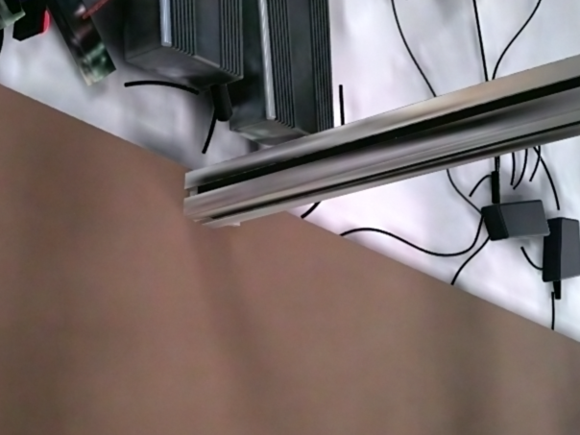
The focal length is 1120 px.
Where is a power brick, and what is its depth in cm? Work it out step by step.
Position in the image: (528, 213)
Endpoints: (512, 201), (516, 239)
Span in pixels = sqrt((516 - 512)^2 + (239 - 201)^2) = 38 px
Physical span ≈ 4.9 cm
Distance = focal length * physical span / span in pixels = 1120 * 4.9 / 38 = 144.4 cm
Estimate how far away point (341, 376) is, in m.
1.076
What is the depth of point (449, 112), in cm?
79.4
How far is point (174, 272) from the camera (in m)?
0.921
